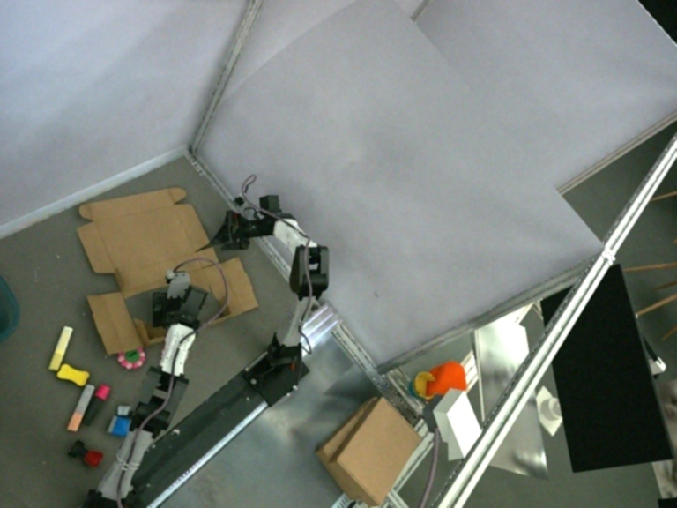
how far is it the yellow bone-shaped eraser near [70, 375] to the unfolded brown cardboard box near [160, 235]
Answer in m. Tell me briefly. Around 0.50 metres, point to point.
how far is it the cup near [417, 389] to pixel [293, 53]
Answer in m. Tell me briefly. Around 1.17 metres, point to point.
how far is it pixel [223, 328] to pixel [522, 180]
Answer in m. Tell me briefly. Around 0.99 metres, point to point.
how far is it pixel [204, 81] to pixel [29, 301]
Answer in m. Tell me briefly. Around 0.80 metres, point to point.
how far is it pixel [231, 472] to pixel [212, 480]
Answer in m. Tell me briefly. Around 0.06 metres, point to point.
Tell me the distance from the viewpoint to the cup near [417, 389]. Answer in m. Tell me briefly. The cup near [417, 389] sits about 1.93 metres away.
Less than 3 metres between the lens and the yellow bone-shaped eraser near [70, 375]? Yes
